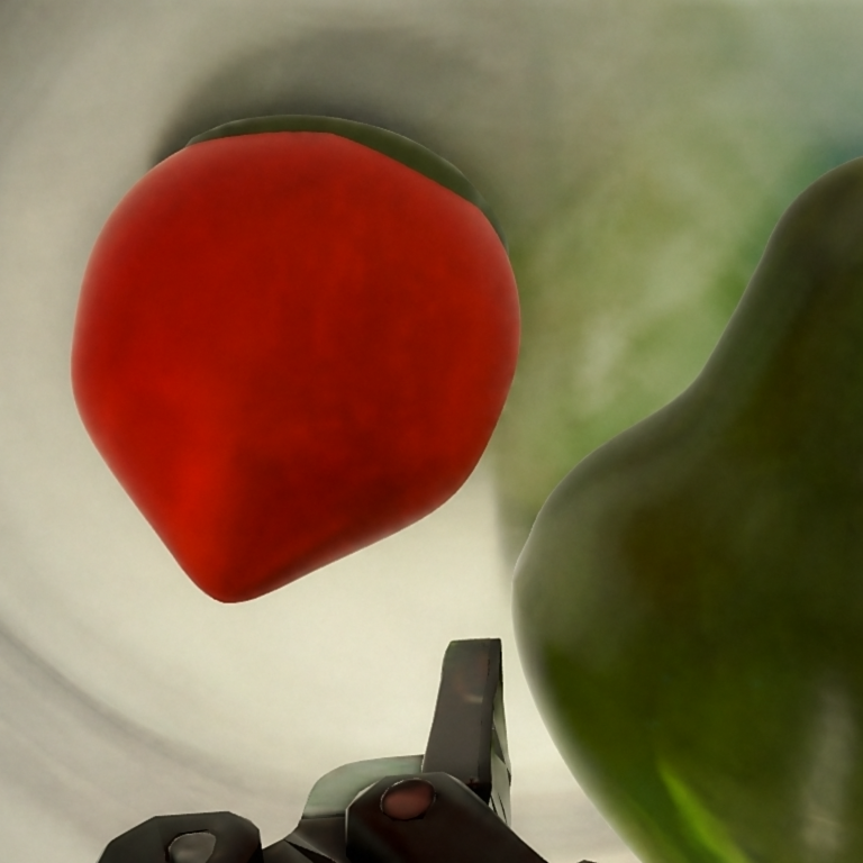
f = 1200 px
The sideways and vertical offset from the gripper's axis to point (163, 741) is 0.091m to the left and 0.022m down.
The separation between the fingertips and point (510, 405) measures 0.051m.
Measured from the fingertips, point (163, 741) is 0.096m away.
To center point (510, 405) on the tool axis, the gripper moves 0.035m to the left and 0.036m up.
